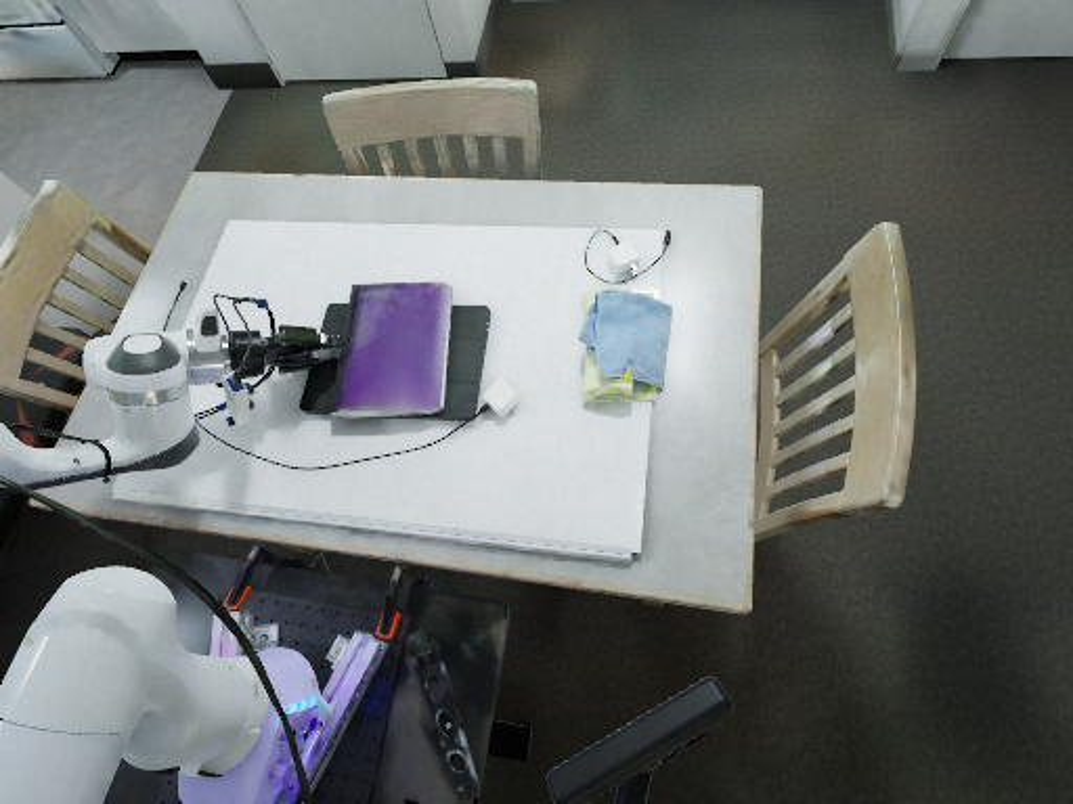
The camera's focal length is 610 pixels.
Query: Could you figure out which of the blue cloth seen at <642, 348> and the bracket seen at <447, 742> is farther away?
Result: The blue cloth
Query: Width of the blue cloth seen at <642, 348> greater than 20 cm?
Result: No
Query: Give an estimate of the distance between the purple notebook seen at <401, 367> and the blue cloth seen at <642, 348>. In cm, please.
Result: 40.1 cm
